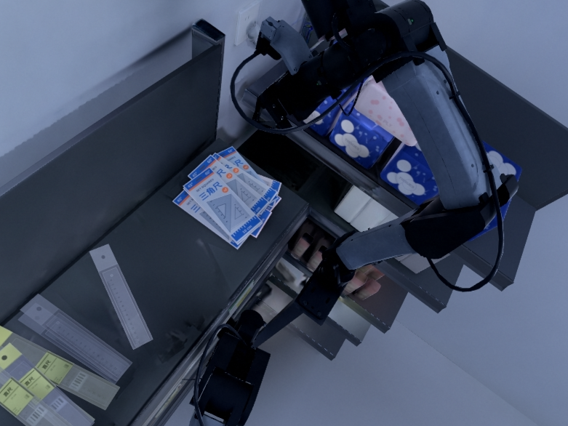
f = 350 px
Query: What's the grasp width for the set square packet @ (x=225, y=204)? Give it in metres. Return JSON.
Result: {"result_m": 0.080}
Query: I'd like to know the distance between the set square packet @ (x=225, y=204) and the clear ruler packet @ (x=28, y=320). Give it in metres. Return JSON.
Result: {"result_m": 0.442}
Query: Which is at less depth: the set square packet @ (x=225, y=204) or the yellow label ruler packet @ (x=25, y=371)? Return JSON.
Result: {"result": "yellow label ruler packet"}
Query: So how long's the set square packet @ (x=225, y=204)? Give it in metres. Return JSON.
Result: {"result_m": 0.191}
